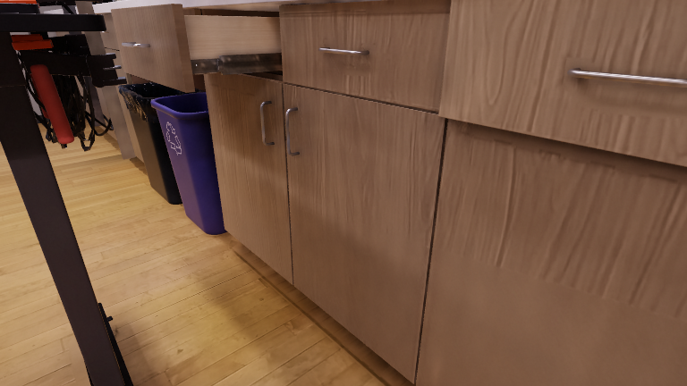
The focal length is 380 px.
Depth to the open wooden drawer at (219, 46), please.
Estimated at 76.7 centimeters.
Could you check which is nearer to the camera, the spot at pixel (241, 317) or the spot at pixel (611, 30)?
The closer one is the spot at pixel (611, 30).
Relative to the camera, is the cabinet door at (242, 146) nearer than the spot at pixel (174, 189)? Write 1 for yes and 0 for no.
1
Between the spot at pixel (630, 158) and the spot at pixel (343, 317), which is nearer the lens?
the spot at pixel (630, 158)
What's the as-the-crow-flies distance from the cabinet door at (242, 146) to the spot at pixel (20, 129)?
roughly 57.0 centimeters
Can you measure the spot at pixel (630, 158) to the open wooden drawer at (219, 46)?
About 71.4 centimeters, straight-line.
